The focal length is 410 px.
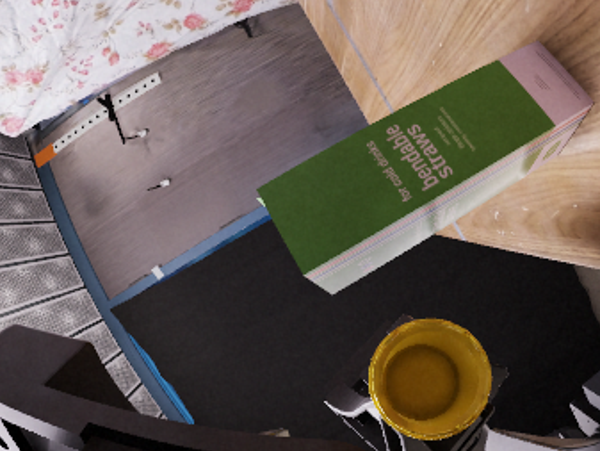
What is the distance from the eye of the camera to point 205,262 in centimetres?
204.6

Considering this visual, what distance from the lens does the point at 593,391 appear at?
0.420 meters

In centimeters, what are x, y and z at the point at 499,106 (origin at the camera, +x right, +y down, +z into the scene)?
(11.1, -6.8, 20.7)

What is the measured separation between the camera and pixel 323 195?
0.216m

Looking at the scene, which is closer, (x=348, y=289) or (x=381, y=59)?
(x=381, y=59)

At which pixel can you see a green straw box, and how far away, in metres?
(410, 184), 0.206 metres

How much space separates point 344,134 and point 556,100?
1.879 meters

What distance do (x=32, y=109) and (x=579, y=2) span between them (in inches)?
45.48

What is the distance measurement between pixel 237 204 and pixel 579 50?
1.958m

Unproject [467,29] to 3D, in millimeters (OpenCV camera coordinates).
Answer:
(131, -160, 289)

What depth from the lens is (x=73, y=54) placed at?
843 mm

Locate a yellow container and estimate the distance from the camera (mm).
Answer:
[426,355], 204 mm

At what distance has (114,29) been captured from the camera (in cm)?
86.7

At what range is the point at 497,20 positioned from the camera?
0.243 metres

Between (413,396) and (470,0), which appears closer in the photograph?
(413,396)

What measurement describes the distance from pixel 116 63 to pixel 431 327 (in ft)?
3.453

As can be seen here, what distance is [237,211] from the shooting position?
82.01 inches

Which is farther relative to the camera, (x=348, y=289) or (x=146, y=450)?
(x=348, y=289)

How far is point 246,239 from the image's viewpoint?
202.9 centimetres
